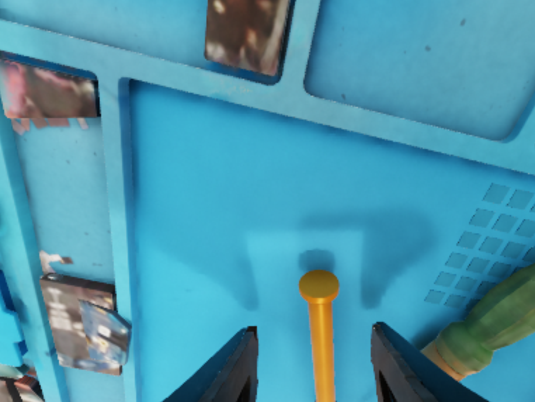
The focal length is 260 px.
You point straight at the surface at (58, 373) after moving 11.3 centimetres to the left and 3.7 centimetres down.
Measured left/right from the fingertips, the surface at (167, 315) sits 5.7 centimetres to the left.
Measured along the approach axis, the fingertips are short of the surface at (58, 373) by 1.4 centimetres.
